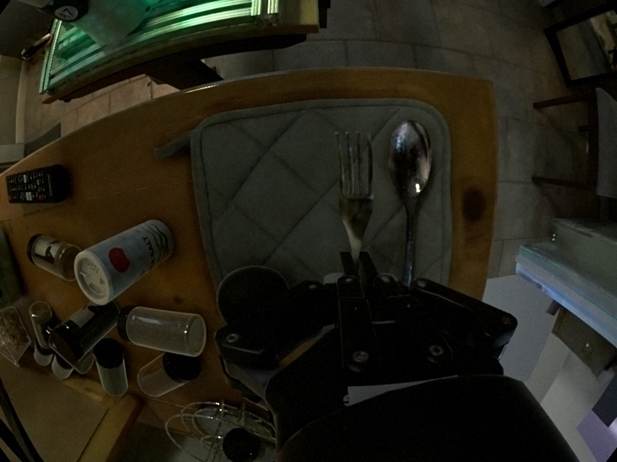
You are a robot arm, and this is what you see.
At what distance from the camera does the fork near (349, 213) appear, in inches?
Estimated at 6.3 inches.
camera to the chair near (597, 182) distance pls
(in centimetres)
I'd say 55.9 centimetres.
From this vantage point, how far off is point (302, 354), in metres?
0.082 metres or so.
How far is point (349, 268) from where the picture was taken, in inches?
5.7 inches, roughly.
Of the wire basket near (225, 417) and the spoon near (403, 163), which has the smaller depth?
The closer one is the spoon.
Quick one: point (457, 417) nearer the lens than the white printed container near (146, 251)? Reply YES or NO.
YES.
